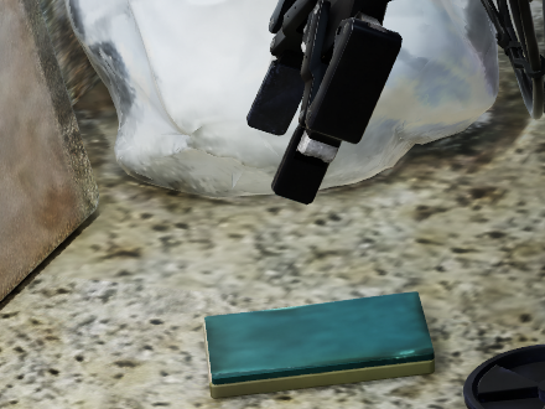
**Question:** What distance is the spot at pixel 82,399 from the camera at?
(a) 3 feet
(b) 5 feet
(c) 2 feet
(d) 10 feet
**Answer:** b

**Question:** Can you estimate how far the spot at pixel 4,182 is from the spot at pixel 476,332?
(a) 2 feet
(b) 1 foot
**Answer:** b

**Question:** Need depth of the green sponge at pixel 377,353 from the camera.
(a) 5 feet
(b) 32 feet
(c) 10 feet
(d) 18 feet
**Answer:** a

**Question:** The spot at pixel 415,43 — depth?
(a) 10 feet
(b) 16 feet
(c) 6 feet
**Answer:** c

**Question:** what is distance of the spot at pixel 4,182 to the camera
(a) 12 feet
(b) 6 feet
**Answer:** b

**Question:** Please report the distance between the lens and the spot at pixel 476,332.
(a) 5 feet
(b) 10 feet
(c) 3 feet
**Answer:** a

**Question:** Quick one: depth of the spot at pixel 316,326?
(a) 5 feet
(b) 3 feet
(c) 2 feet
**Answer:** a

